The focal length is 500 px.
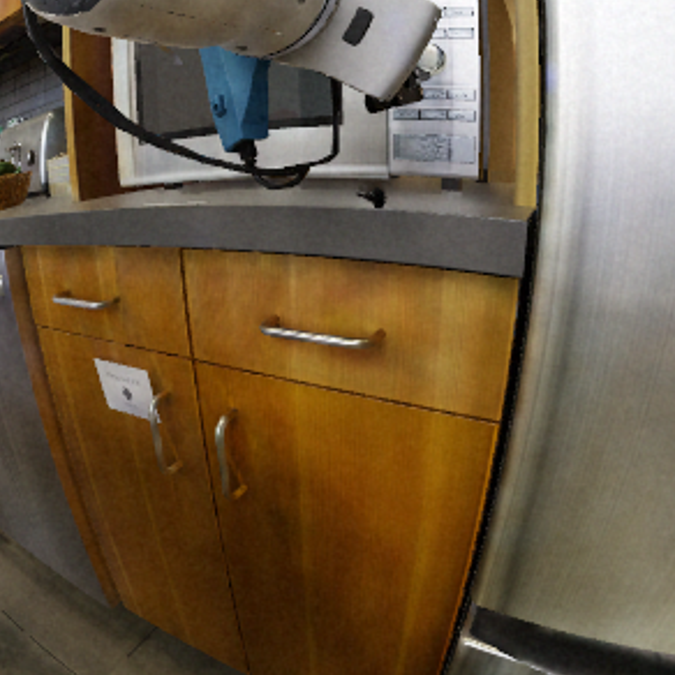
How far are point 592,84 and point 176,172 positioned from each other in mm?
570

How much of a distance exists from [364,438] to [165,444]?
26.5 cm

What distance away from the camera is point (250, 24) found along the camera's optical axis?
195mm

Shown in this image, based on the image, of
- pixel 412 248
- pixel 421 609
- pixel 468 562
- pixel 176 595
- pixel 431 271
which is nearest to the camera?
pixel 412 248

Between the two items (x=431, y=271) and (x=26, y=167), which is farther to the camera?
(x=26, y=167)

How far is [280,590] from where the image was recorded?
0.565 metres

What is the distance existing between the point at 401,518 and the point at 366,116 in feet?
1.302

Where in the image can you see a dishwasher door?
(8, 405)

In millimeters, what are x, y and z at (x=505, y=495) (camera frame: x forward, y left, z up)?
(165, -60, -56)

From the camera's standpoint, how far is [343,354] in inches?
16.24

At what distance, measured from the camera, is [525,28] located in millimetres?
344

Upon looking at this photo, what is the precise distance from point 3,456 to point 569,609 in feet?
3.120

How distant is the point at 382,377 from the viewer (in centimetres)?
40.4

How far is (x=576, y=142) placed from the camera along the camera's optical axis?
118mm

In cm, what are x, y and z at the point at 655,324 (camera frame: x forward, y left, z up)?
(12.2, -9.0, 0.5)

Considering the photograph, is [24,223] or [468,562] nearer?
[468,562]

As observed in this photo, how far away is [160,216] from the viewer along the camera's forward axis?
0.416 meters

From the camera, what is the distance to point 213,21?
0.178m
